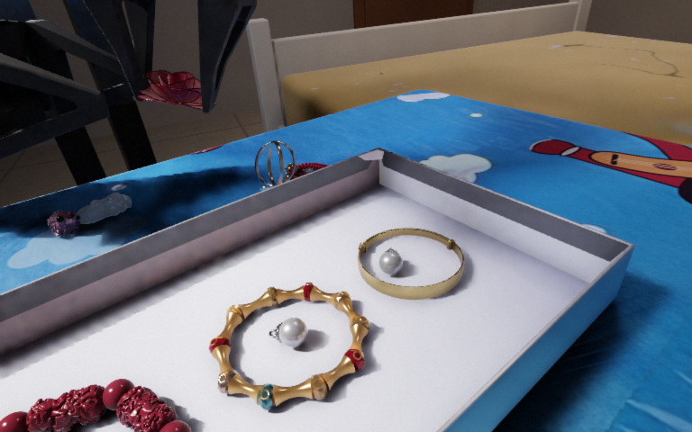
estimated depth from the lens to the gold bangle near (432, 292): 205mm
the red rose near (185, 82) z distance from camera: 255mm
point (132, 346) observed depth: 193mm
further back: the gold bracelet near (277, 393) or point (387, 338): Point (387, 338)
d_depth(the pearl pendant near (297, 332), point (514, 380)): 38mm
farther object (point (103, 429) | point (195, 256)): Point (195, 256)
